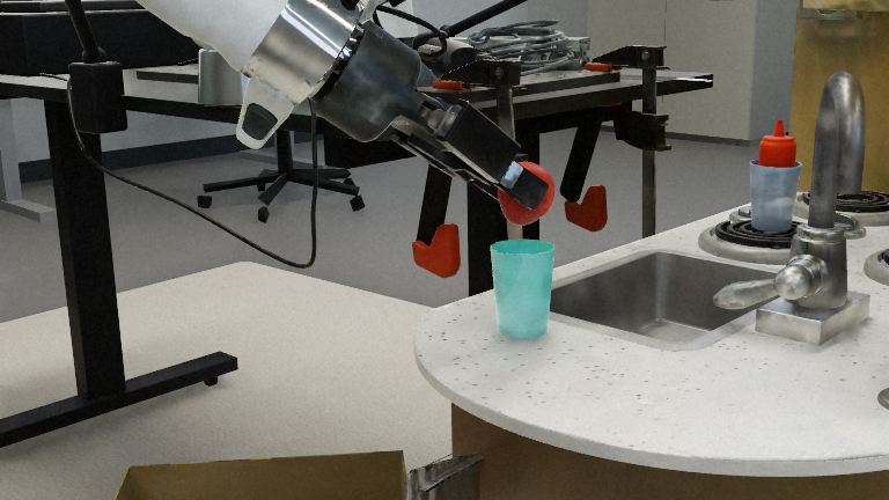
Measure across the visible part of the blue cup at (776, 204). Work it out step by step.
Physical size: about 6.3 cm
Edge pixels: (776, 168), (776, 231)
Apparent size = 231 - 168 = 63 px
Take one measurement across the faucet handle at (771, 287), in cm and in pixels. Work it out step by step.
Physical size: about 7.6 cm
Edge pixels: (721, 307), (819, 270)
Apparent size = sqrt((819 - 721)^2 + (307 - 270)^2) = 105 px
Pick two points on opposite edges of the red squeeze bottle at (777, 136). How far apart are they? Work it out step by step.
Physical size: about 4.6 cm
Edge pixels: (776, 167), (779, 120)
Apparent size = sqrt((779 - 776)^2 + (167 - 120)^2) = 47 px
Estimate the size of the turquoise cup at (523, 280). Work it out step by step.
Physical size: about 7.8 cm
Edge pixels: (523, 239), (523, 339)
Apparent size = 339 - 239 = 100 px
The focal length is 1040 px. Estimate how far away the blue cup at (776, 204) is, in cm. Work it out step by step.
Depth = focal length * physical size / apparent size = 1040 * 6.3 / 63 = 104.0 cm
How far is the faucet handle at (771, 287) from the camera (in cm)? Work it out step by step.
Depth = focal length * physical size / apparent size = 1040 * 7.6 / 105 = 75.3 cm
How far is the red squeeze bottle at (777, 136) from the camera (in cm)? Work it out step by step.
Depth = focal length * physical size / apparent size = 1040 * 4.6 / 47 = 101.8 cm
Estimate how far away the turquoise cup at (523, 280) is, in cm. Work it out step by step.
Depth = focal length * physical size / apparent size = 1040 * 7.8 / 100 = 81.1 cm
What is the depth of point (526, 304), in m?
0.76
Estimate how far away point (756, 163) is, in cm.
102.6
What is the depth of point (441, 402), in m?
2.08
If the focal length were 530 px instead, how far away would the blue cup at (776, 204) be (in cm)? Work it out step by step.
Depth = focal length * physical size / apparent size = 530 * 6.3 / 63 = 53.0 cm
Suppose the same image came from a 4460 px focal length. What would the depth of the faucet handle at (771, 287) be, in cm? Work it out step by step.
Depth = focal length * physical size / apparent size = 4460 * 7.6 / 105 = 322.8 cm
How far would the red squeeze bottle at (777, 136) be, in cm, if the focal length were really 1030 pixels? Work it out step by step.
Depth = focal length * physical size / apparent size = 1030 * 4.6 / 47 = 100.8 cm
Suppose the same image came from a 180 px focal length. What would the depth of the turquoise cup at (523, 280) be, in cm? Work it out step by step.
Depth = focal length * physical size / apparent size = 180 * 7.8 / 100 = 14.0 cm
